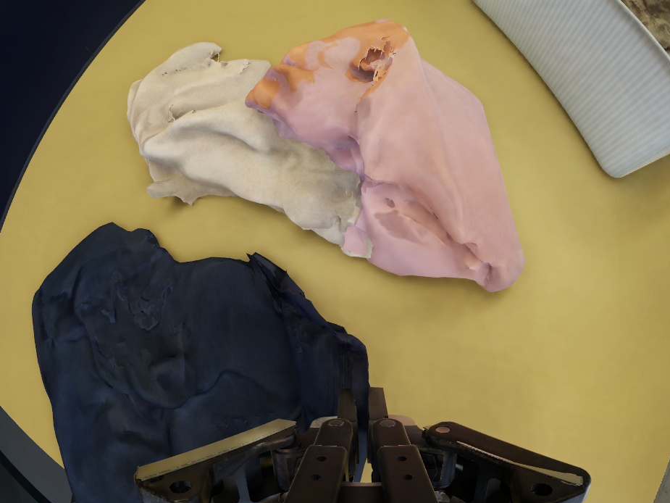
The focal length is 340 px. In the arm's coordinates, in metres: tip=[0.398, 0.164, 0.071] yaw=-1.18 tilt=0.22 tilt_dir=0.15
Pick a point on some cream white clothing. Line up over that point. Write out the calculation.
Cream white clothing: pixel (197, 144)
Spot straight below the gripper: (359, 380)
Error right in the picture ≈ -0.139 m
Error up in the picture ≈ 0.188 m
Picture right, in the arm's axes = (cos(yaw), sin(yaw)) = (cos(-1.18), sin(-1.18)) = (0.381, -0.925)
Picture up, in the arm's axes = (-sin(yaw), cos(yaw)) = (0.925, 0.381)
Move = error right · picture right + error up · picture up = -0.139 · (0.381, -0.925) + 0.188 · (0.925, 0.381) = (0.121, 0.200) m
Goal = tip + move = (0.398, 0.164) + (0.121, 0.200) = (0.519, 0.364) m
Length of the move = √(0.121² + 0.200²) = 0.234 m
Lined up before the move (within 0.02 m)? 0.234 ≥ 0.02, so no
